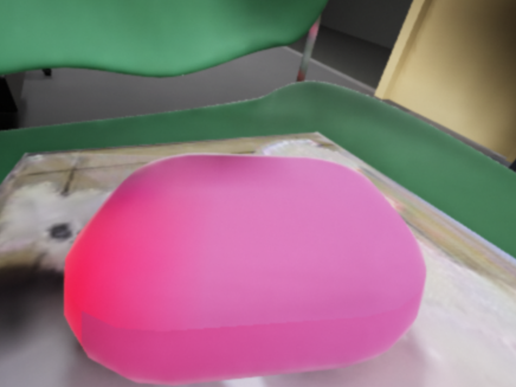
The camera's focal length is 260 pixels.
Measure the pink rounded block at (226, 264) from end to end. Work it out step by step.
Real size ≈ 8.4 cm
Endpoints: (65, 281), (419, 244)
Apparent size = √((419 - 65)² + (281 - 244)²) = 356 px
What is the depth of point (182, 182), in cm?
8.1
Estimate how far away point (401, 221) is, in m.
0.078
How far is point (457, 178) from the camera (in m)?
0.195
